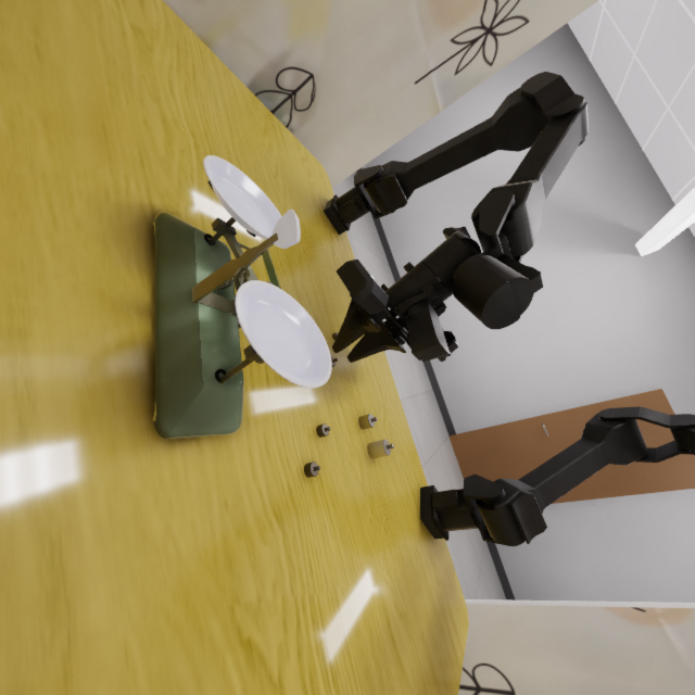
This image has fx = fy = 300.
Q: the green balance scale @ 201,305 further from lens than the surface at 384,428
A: No
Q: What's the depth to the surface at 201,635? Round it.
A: 0.19 meters
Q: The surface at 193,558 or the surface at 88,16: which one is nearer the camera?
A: The surface at 193,558
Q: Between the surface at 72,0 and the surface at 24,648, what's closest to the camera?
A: The surface at 24,648
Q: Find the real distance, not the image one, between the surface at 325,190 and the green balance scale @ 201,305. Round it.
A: 0.57 meters
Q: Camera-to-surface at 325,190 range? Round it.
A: 0.69 meters
